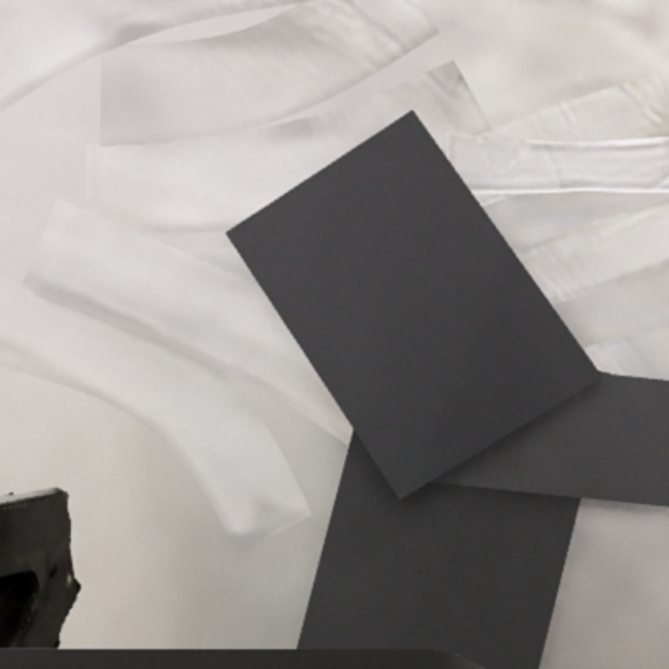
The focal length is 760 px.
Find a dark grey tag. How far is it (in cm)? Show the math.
Position in the image: (442, 360)
Edges: (324, 168), (501, 438)
Span in pixels = √((501 - 324)² + (438 - 168)²) = 323 px
True span ≈ 9.8 cm
Distance from the camera = focal length · true span / span in pixels = 760 · 9.8 / 323 = 23.1 cm
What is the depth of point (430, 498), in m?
0.229
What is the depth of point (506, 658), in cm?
22.6
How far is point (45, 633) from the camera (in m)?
0.096
